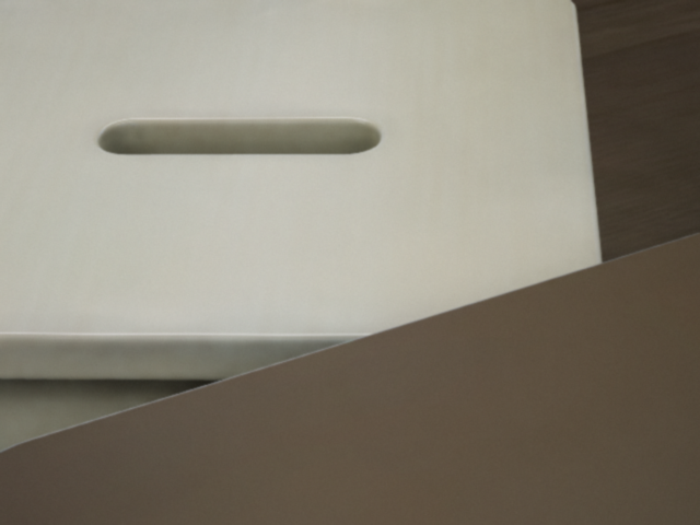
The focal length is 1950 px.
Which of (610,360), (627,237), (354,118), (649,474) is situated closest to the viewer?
(649,474)

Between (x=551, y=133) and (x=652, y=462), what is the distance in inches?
5.31

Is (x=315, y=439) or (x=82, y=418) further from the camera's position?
(x=82, y=418)

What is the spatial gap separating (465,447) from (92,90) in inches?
6.86

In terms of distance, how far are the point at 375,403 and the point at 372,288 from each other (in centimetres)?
6.1

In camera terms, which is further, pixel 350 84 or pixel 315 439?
pixel 350 84

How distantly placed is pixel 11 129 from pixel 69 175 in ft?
0.086

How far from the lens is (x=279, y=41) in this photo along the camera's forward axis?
450 mm

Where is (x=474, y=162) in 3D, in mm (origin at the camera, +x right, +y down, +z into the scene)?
(25, -20, 396)

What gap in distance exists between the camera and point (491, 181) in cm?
38.9

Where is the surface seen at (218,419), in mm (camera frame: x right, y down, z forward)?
(-20, 24, 295)

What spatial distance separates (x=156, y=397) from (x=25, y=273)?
34 mm

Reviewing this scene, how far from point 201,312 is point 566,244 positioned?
0.231 feet

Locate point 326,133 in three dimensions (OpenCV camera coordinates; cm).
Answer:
(-0.5, -2.8, 41.7)

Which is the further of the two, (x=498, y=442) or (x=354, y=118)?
(x=354, y=118)

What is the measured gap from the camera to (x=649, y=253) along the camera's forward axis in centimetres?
33.2

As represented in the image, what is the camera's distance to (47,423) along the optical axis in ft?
1.202

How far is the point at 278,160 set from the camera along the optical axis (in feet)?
1.311

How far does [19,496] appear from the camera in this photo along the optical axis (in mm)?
281

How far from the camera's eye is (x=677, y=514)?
0.273 metres

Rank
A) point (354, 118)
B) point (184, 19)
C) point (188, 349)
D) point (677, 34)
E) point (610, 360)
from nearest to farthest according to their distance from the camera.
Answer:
point (610, 360) → point (188, 349) → point (354, 118) → point (184, 19) → point (677, 34)

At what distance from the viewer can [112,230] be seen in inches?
14.85

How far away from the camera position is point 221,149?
0.420m
